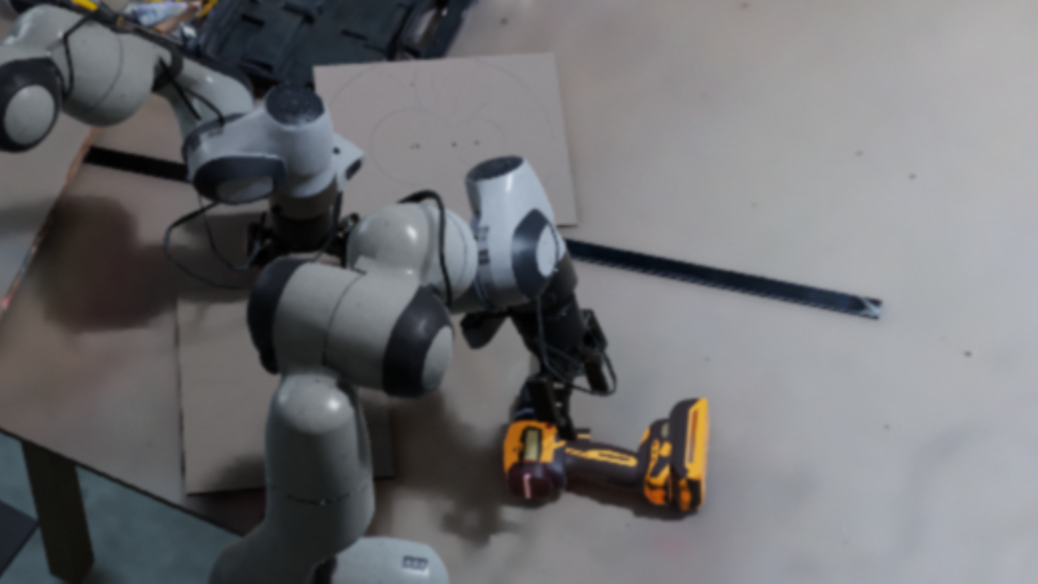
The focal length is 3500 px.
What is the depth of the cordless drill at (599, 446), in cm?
421.4
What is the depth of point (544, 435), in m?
4.21
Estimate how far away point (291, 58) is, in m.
4.67
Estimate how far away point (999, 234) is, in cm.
442.1
